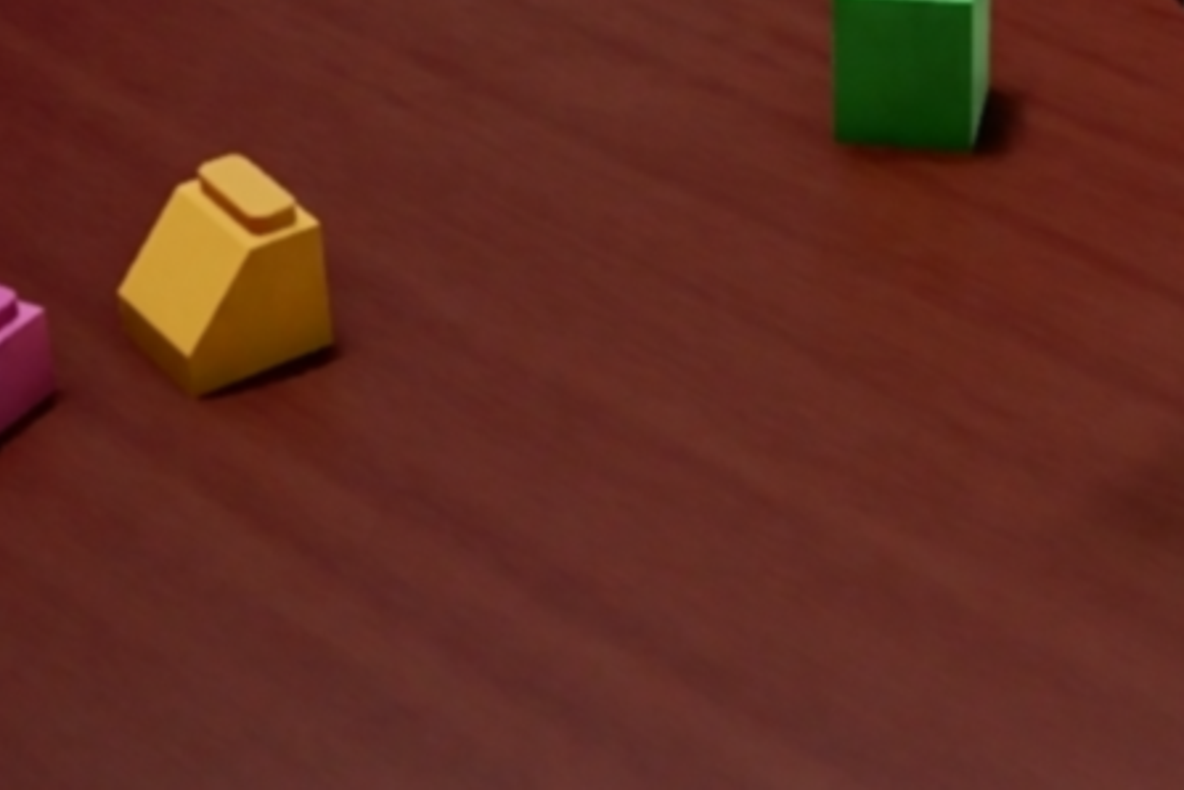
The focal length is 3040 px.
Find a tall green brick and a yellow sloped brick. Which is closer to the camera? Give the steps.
Tall green brick: pixel (915, 49), depth ~ 68.2 cm
Yellow sloped brick: pixel (231, 306), depth ~ 60.5 cm
Compare the depths: 60.5 < 68.2
Closer to the camera: yellow sloped brick
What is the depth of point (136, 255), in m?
0.66
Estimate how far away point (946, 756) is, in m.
0.51
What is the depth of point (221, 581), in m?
0.56
